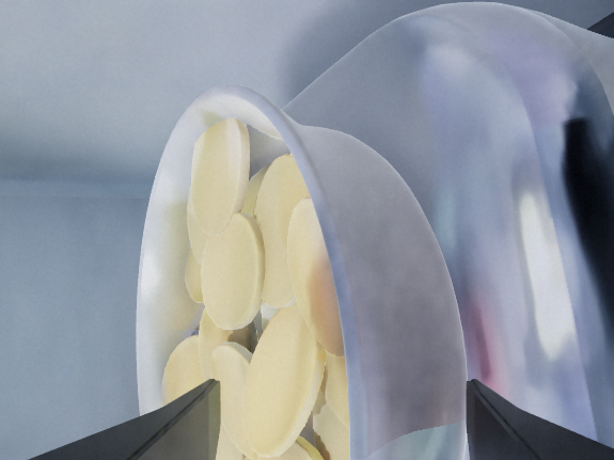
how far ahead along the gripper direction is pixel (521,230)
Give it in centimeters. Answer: Estimated 3 centimeters.
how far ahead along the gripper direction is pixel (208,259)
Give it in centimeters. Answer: Estimated 9 centimeters.
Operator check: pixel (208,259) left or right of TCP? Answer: Looks like left.
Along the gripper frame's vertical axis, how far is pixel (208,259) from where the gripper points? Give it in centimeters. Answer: Shift 3 centimeters up.
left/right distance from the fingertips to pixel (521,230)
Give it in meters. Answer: I'd say 0.05 meters to the right.
